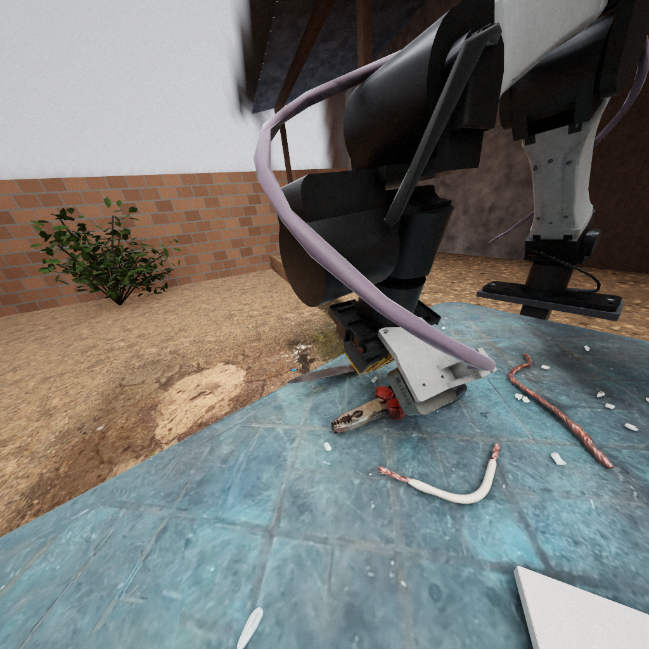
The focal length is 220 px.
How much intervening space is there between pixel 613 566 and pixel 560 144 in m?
0.399

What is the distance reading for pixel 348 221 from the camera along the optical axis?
0.390 ft

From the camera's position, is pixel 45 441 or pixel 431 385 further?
pixel 45 441

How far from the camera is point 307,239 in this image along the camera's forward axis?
87mm

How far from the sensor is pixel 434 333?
90mm

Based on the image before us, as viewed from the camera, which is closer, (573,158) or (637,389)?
(637,389)

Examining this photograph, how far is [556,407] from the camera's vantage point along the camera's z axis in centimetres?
22.0

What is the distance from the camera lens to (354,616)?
0.406 feet

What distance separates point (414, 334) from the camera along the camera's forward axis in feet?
0.294

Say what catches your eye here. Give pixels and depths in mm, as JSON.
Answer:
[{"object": "knife", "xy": [334, 371], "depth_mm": 301}, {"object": "pliers", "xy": [393, 411], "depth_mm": 230}, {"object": "bare twisted copper wire", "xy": [603, 459], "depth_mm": 177}, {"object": "white scrap", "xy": [251, 621], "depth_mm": 124}, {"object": "short white insulated wire", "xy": [491, 466], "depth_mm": 181}]

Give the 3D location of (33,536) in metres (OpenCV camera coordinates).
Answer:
(-0.235, 0.171, 0.174)

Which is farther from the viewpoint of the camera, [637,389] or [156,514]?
[637,389]

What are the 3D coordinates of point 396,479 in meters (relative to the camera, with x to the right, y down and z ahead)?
(0.062, 0.133, 0.184)

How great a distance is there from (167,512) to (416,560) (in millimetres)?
195

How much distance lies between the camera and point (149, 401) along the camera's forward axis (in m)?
1.465

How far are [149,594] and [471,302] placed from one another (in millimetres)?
1856

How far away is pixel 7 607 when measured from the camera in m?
0.140

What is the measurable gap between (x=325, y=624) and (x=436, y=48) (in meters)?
0.305
